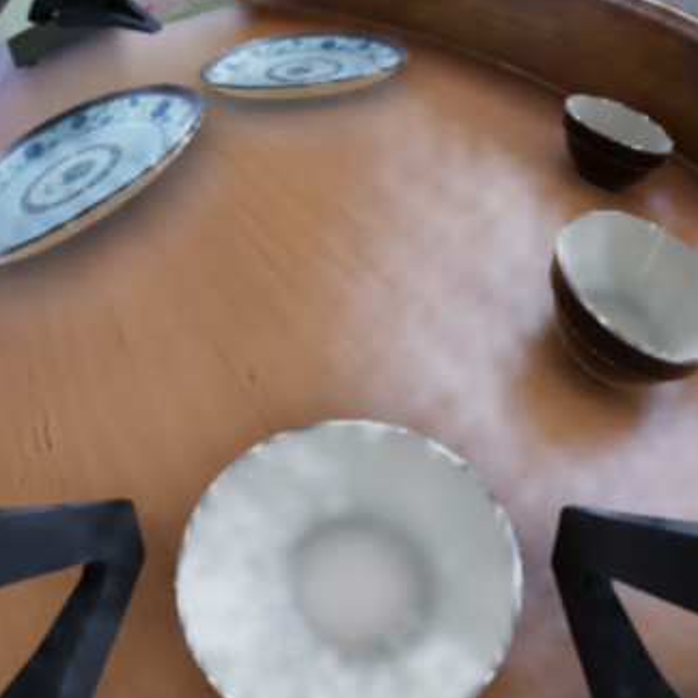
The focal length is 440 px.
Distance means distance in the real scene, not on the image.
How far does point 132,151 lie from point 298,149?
0.099m

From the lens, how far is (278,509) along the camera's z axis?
90 millimetres

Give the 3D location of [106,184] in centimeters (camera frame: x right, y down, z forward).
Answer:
(-12.8, -8.6, 19.3)

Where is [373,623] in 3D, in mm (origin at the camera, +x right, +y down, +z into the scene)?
(5, 61, 84)

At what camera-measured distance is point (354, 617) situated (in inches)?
3.34

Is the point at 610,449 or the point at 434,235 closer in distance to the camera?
the point at 610,449

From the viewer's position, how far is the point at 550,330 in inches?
5.30

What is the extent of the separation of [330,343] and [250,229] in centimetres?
6.8

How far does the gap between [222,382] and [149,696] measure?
0.304 ft

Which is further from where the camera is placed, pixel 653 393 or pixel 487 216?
pixel 487 216

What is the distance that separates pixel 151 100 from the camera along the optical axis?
24.0 centimetres

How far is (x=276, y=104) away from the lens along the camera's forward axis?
0.246 m

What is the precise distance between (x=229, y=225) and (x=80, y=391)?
0.089 meters

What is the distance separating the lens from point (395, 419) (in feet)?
0.391

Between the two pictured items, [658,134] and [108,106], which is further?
[108,106]

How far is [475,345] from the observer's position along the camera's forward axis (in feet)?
0.434

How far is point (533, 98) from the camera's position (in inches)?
9.98
